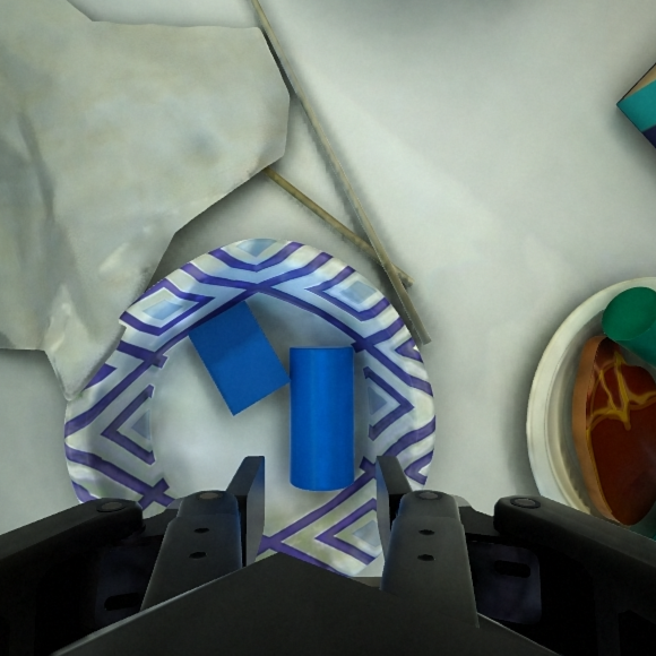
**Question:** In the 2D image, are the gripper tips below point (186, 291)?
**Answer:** yes

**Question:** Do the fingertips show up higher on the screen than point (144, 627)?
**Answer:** yes

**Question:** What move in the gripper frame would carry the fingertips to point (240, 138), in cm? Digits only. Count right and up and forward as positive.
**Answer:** -3.9, 13.7, 7.5

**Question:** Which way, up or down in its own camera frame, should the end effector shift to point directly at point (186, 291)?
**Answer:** up

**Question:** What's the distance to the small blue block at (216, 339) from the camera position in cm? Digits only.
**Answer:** 22.3

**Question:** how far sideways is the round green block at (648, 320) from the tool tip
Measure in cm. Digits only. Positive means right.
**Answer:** 14.7

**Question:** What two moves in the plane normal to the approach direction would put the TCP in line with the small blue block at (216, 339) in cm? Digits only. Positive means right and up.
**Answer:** -4.7, 4.4

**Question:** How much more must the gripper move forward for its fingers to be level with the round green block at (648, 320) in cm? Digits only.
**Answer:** 7.4

